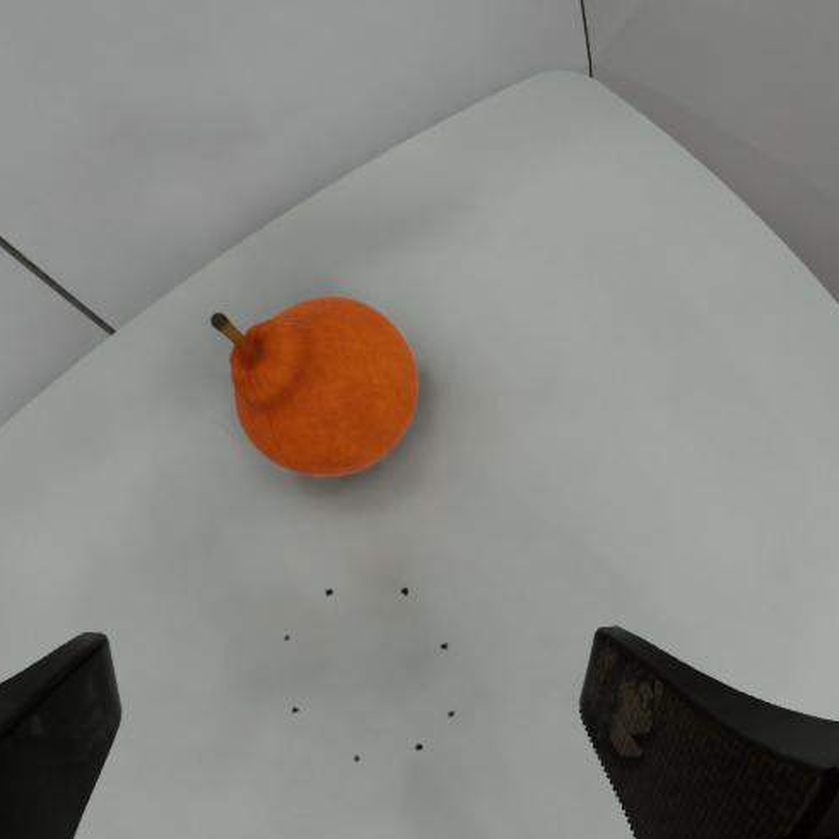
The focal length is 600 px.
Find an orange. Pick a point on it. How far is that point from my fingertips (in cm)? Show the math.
Where the fingertips would meet: at (354, 676), depth ≈ 11.7 cm
Orange: at (305, 375), depth ≈ 22.8 cm
Ahead = object depth - fingertip depth = 22.8 - 11.7 = 11.1 cm
Right of the fingertips ≈ -1.6 cm
Down from the fingertips ≈ -7.8 cm
Distance = sqrt(ahead^2 + right^2 + down^2) = sqrt(11.1^2 + (-1.6)^2 + (-7.8)^2) = 13.7 cm
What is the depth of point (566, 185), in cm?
29.4
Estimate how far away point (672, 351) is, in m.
0.249
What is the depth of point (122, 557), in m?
0.321
